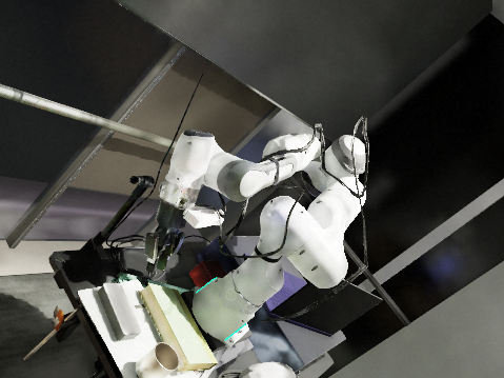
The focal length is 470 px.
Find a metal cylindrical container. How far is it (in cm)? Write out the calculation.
Pixel: (150, 373)
Endpoints: (146, 353), (166, 375)
Size in pixels = √((166 − 146)² + (375 − 353)²) = 30 px
Physical size ≈ 5.9 cm
Distance from the camera = focal length × physical size / size in pixels = 470 × 5.9 / 30 = 92.4 cm
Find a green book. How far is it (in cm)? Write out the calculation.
Pixel: (176, 332)
Endpoints: (155, 284), (198, 370)
Size in pixels = √((198 − 155)² + (370 − 284)²) = 96 px
Physical size ≈ 22.5 cm
Distance from the camera = focal length × physical size / size in pixels = 470 × 22.5 / 96 = 110.2 cm
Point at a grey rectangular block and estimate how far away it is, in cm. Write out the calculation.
Pixel: (117, 302)
Endpoints: (107, 283), (130, 338)
Size in pixels = √((130 − 107)² + (338 − 283)²) = 60 px
Physical size ≈ 13.1 cm
Distance from the camera = focal length × physical size / size in pixels = 470 × 13.1 / 60 = 102.6 cm
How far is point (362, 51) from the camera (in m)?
2.449
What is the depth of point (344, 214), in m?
1.187
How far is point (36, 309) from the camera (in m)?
2.203
